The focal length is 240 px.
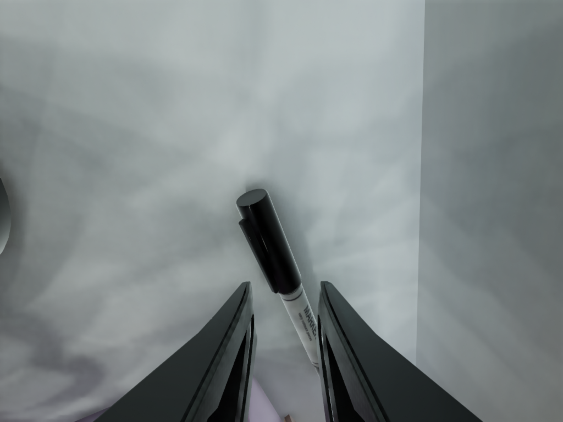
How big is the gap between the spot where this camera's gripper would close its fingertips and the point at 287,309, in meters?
0.02

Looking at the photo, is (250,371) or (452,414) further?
(250,371)

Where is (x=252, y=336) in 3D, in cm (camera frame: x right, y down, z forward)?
(-1.0, 4.4, 8.5)

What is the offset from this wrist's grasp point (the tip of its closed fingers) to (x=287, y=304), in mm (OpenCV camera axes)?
(2, 7, 10)

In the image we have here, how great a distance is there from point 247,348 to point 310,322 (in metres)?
0.04

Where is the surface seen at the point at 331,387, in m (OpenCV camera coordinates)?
(0.016, 0.056, 0.076)

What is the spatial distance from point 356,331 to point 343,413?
2.9cm

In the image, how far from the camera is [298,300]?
10.4 cm

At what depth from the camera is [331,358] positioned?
0.08 metres

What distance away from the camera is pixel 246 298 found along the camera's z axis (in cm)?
7.9

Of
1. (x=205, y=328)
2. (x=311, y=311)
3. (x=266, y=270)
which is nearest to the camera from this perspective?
(x=205, y=328)

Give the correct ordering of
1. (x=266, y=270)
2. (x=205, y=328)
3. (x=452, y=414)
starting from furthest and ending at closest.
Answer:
1. (x=266, y=270)
2. (x=205, y=328)
3. (x=452, y=414)

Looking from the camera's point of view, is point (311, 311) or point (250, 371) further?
point (311, 311)

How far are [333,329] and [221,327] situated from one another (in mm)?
30

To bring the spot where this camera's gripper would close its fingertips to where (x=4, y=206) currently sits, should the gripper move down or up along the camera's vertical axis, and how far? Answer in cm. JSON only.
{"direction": "up", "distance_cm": 3.5}

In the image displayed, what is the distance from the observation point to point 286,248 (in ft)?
0.30

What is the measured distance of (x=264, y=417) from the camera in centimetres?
13.2

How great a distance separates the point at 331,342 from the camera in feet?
0.22

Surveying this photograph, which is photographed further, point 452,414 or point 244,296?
point 244,296

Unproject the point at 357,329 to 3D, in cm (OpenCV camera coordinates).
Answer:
(1.9, 3.1, 6.1)

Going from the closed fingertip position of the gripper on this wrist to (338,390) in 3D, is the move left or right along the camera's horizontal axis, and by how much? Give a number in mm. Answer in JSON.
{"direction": "right", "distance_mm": 17}

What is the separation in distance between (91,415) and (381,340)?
0.16m

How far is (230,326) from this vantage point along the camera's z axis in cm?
6.4

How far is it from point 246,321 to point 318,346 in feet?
0.10

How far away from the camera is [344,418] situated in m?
0.07

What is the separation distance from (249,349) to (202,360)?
0.116 feet

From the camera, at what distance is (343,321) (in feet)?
0.21
